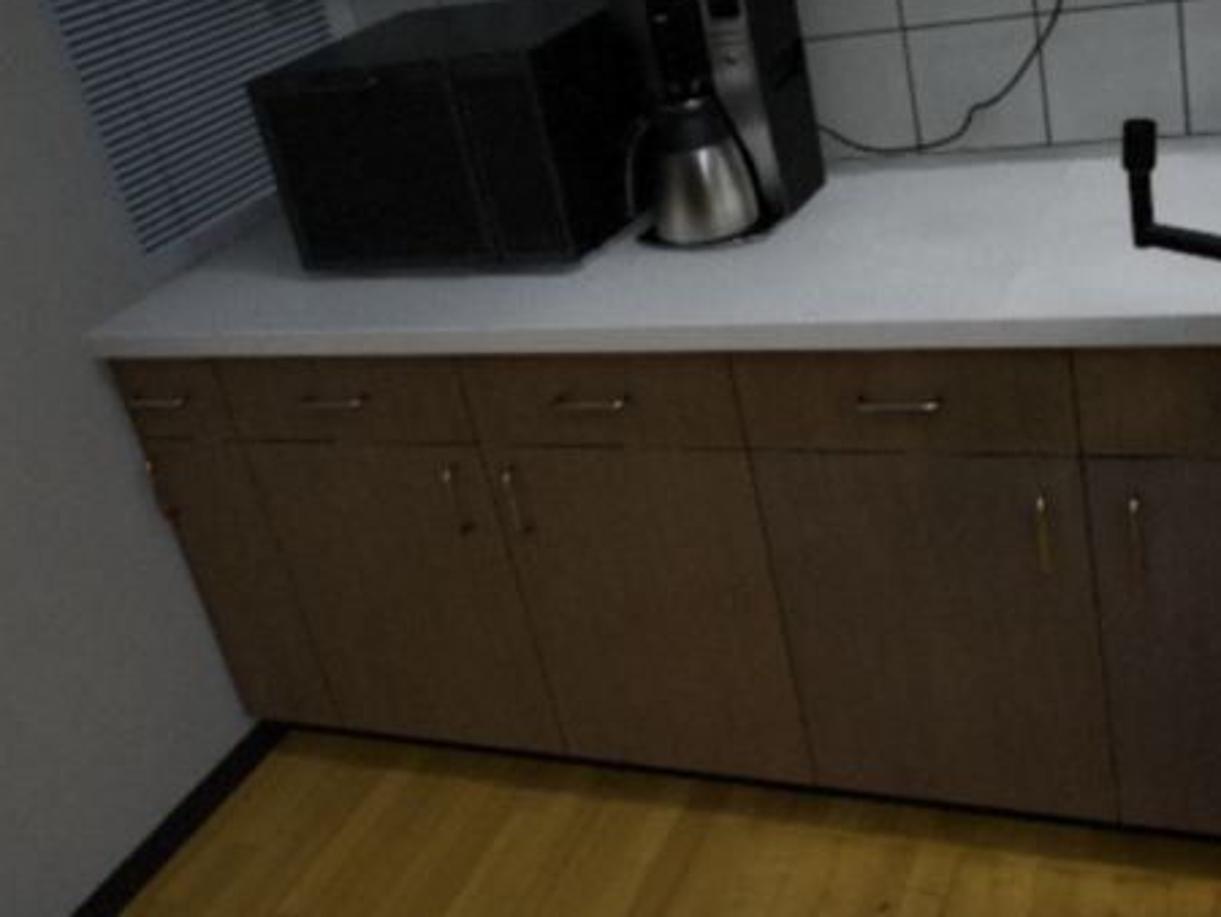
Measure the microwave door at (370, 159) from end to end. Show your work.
Actual span ≈ 30.6 cm
Edges: (347, 70), (398, 268)
Span in pixels = √((398 − 347)² + (268 − 70)²) = 204 px
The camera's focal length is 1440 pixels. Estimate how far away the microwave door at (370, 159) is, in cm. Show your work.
Distance from the camera = focal length × actual span / span in pixels = 1440 × 30.6 / 204 = 216.0 cm
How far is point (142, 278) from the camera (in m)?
2.372
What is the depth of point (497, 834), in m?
2.305
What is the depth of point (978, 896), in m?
2.000
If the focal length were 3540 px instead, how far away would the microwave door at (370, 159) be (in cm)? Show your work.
Distance from the camera = focal length × actual span / span in pixels = 3540 × 30.6 / 204 = 531.0 cm
